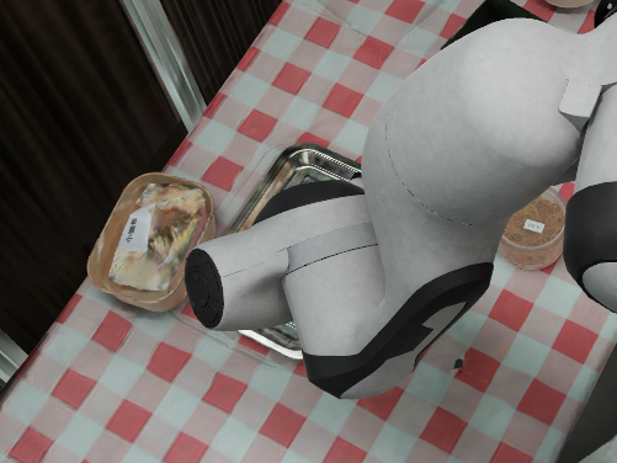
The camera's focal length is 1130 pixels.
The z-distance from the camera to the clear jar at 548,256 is 128 centimetres.
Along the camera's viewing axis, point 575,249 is 58 centimetres out.
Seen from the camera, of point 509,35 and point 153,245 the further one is point 153,245.
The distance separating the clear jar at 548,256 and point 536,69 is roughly 70 centimetres.
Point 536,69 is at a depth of 61 centimetres.
